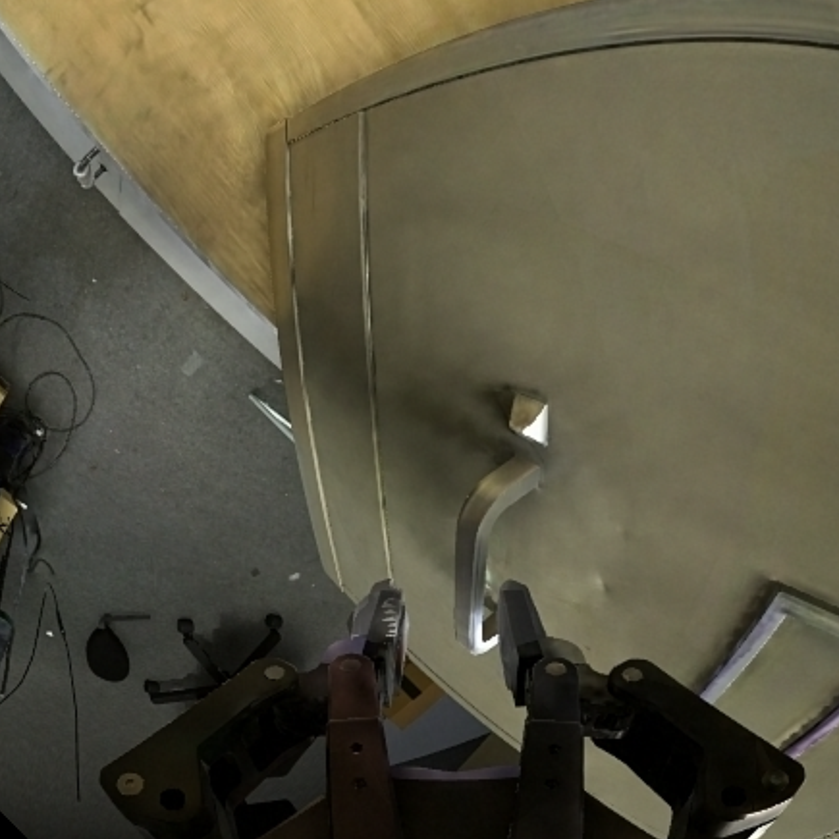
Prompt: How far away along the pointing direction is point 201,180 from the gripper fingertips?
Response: Around 9.2cm to go.

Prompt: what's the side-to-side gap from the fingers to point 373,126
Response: I'd say 3.3cm left.

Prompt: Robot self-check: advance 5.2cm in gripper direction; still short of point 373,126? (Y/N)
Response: N

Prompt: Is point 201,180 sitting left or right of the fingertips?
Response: It's left for point 201,180.

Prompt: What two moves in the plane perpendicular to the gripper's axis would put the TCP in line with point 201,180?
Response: Shift 15.8cm left and 20.4cm up.

